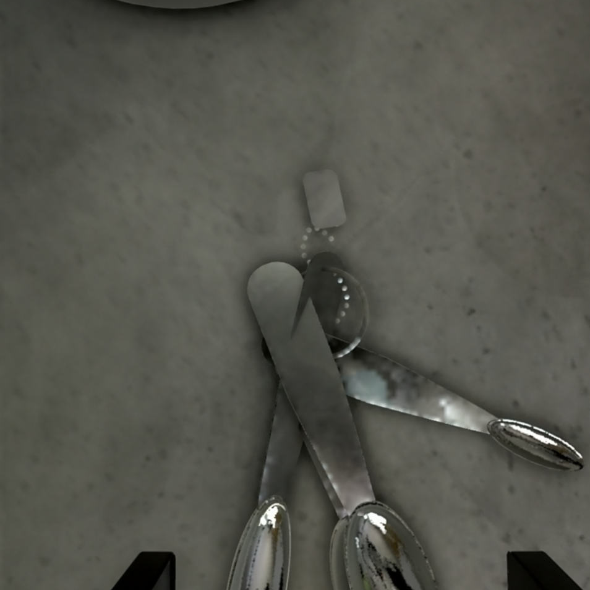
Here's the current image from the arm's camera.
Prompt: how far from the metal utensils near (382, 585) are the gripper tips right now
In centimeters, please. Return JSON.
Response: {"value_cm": 4.0}

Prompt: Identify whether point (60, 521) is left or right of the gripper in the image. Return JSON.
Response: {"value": "left"}

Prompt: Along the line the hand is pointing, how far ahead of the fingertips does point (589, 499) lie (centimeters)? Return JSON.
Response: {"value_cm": 3.2}

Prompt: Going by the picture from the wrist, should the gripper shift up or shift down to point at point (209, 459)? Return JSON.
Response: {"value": "up"}

